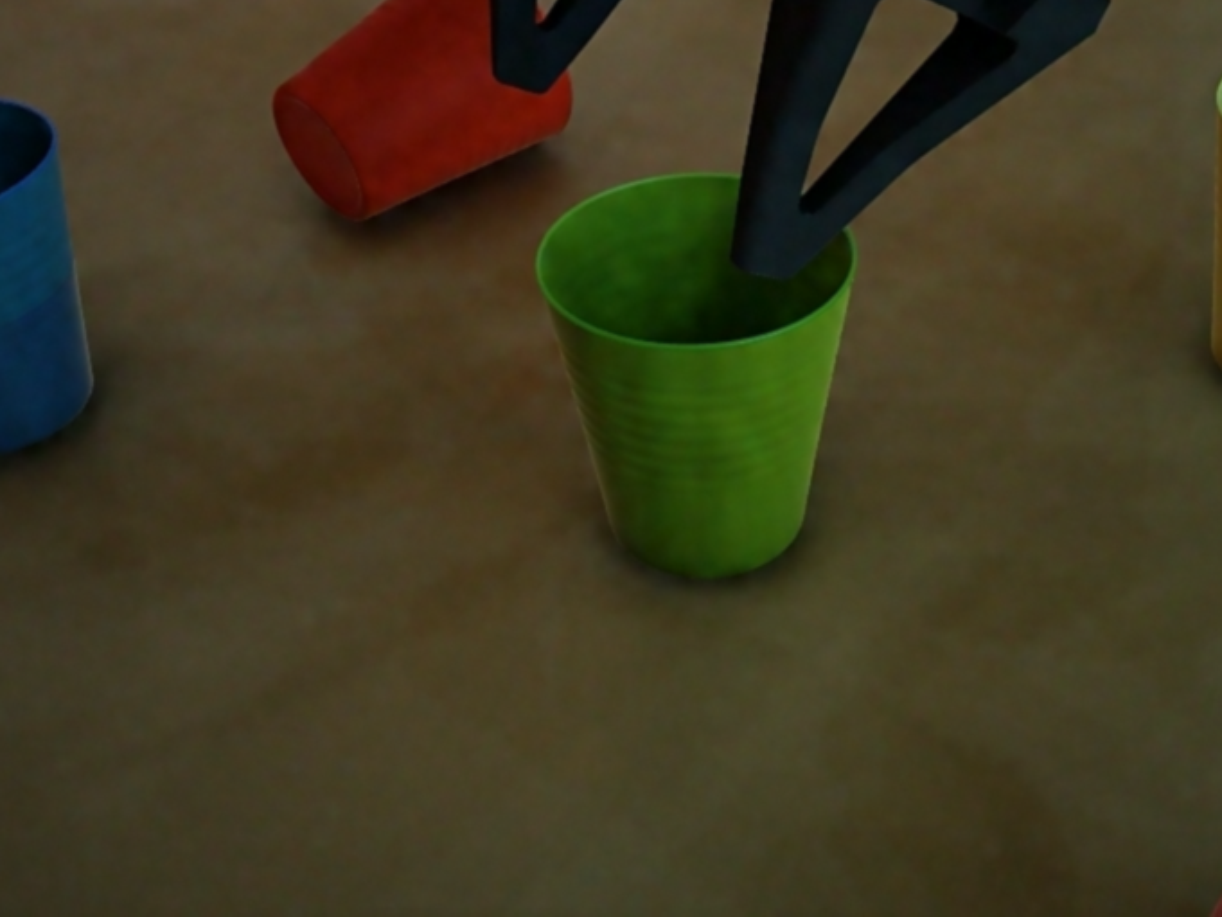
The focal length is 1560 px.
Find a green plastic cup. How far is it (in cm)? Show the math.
Location: (665, 293)
Edge pixels: (633, 557), (715, 173)
Size in the image = sqrt((715 - 633)**2 + (557 - 173)**2) = 393 px
Physical size ~ 10.1 cm
Distance from the camera = focal length * physical size / size in the image = 1560 * 10.1 / 393 = 40.1 cm
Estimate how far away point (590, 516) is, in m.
0.421
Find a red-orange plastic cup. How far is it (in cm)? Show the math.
Location: (453, 115)
Edge pixels: (362, 19), (469, 172)
Size in the image = sqrt((469 - 362)**2 + (172 - 19)**2) = 187 px
Physical size ~ 6.2 cm
Distance from the camera = focal length * physical size / size in the image = 1560 * 6.2 / 187 = 51.7 cm
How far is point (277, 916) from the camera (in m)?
0.327
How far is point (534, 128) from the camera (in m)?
0.554
